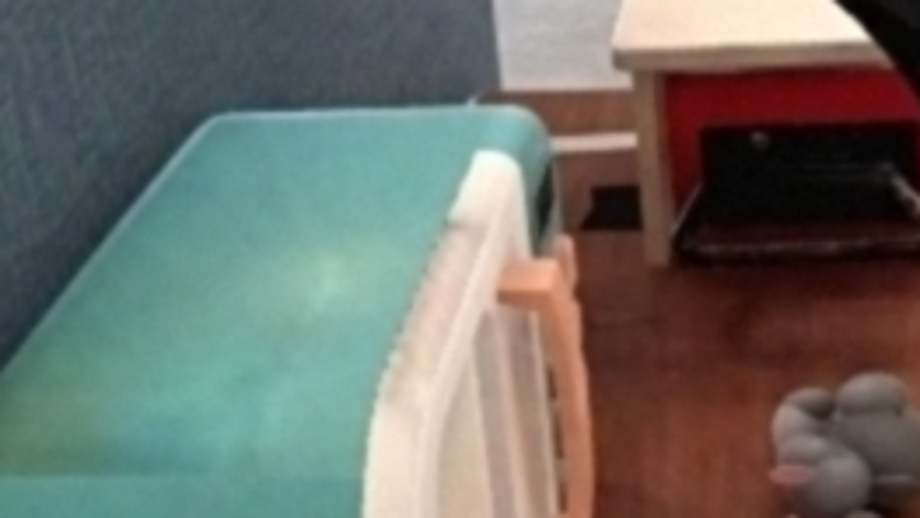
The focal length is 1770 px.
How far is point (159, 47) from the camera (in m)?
0.546
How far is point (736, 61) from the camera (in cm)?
68.6
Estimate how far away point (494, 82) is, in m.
1.018
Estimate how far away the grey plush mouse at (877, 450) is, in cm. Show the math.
Real span: about 5.0 cm
Edges: (811, 517), (919, 409)
Span in pixels = sqrt((919 - 811)^2 + (517 - 409)^2) = 153 px
Distance = focal length * real span / span in pixels = 1770 * 5.0 / 153 = 57.8 cm
